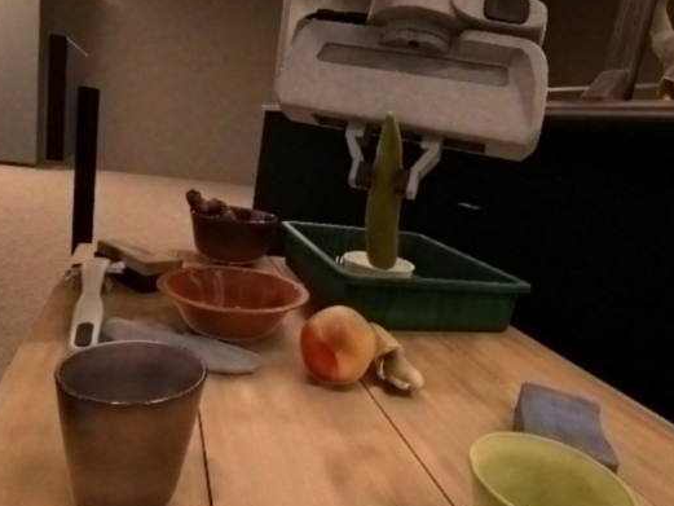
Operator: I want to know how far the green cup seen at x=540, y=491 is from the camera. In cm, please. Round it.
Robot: Roughly 30 cm.
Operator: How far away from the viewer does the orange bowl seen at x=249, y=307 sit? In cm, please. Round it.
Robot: Approximately 62 cm.
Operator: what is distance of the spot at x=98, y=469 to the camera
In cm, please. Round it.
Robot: It's roughly 26 cm from the lens.
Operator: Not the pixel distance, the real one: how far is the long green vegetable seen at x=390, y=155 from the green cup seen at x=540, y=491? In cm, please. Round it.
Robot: approx 23 cm
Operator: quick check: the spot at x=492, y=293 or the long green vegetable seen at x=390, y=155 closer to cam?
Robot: The long green vegetable seen at x=390, y=155 is in front.
